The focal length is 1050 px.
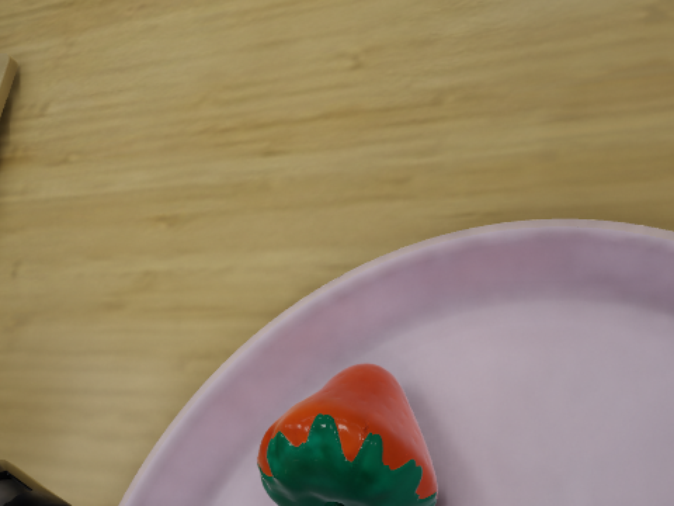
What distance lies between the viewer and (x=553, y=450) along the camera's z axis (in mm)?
276

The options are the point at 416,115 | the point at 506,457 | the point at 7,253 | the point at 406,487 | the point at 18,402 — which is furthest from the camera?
the point at 7,253

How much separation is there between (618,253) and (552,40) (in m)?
0.10

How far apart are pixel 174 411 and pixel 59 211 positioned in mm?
121

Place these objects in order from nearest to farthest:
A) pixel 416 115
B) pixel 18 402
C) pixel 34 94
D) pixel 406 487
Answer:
pixel 406 487 < pixel 416 115 < pixel 18 402 < pixel 34 94

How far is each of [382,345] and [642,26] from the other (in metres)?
0.13

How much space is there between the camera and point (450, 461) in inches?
11.39

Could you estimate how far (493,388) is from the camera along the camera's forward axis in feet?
0.96

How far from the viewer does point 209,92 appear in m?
0.42

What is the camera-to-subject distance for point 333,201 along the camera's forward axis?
35.9 cm

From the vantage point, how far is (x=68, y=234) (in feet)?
1.38

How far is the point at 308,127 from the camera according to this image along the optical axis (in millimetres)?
382

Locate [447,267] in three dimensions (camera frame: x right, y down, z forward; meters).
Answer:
(0.032, 0.004, 0.304)

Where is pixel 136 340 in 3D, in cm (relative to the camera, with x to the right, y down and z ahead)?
(-7.1, 3.1, 37.4)

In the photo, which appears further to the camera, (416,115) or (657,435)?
(416,115)

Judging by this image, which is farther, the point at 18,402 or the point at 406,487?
the point at 18,402

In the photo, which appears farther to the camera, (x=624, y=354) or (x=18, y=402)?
(x=18, y=402)

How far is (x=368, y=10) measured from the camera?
39.5cm

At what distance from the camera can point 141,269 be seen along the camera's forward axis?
0.39 metres

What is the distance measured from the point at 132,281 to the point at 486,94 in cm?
14.6

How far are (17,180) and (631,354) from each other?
0.934 feet

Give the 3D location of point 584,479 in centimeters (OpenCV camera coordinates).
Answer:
(6.4, 5.8, 26.9)

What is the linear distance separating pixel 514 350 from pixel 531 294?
17mm
